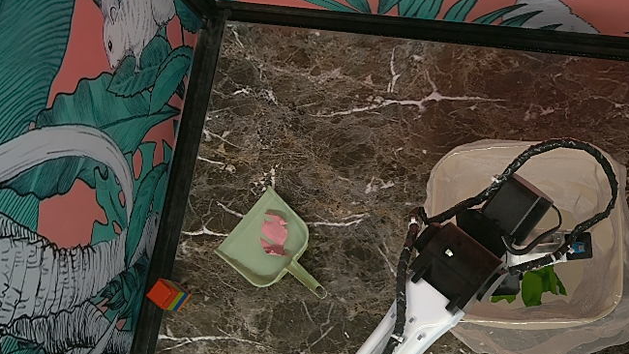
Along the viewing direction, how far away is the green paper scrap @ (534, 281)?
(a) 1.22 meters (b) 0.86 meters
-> a
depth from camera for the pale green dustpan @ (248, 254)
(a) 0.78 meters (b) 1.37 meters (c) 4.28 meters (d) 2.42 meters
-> b
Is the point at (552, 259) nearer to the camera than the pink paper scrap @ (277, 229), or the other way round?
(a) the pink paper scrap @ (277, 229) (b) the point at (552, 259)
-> b
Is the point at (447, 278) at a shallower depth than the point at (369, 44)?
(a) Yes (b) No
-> a
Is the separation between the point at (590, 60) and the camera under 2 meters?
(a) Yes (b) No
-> a
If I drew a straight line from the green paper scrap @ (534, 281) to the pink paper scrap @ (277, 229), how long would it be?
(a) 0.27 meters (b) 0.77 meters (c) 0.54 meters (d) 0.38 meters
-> d
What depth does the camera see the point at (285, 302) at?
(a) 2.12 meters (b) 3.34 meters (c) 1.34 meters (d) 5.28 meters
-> c
